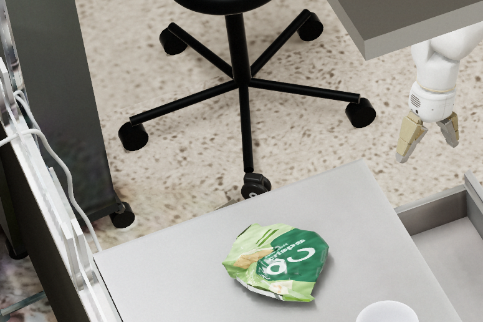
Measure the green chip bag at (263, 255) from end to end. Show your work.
Physical span ~ 18.6 cm
Edges: (231, 246), (320, 272)
Apparent span = sqrt((320 - 231)**2 + (272 - 246)**2) = 93 px
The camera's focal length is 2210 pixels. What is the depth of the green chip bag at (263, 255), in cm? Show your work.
Depth = focal length * physical span / apparent span = 2210 * 18.6 / 93 = 442.0 cm
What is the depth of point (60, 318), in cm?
517.8
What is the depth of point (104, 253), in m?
4.525
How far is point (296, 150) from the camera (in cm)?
579.0
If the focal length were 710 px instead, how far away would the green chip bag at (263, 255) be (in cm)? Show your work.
Depth = focal length * physical span / apparent span = 710 * 18.6 / 93 = 142.0 cm
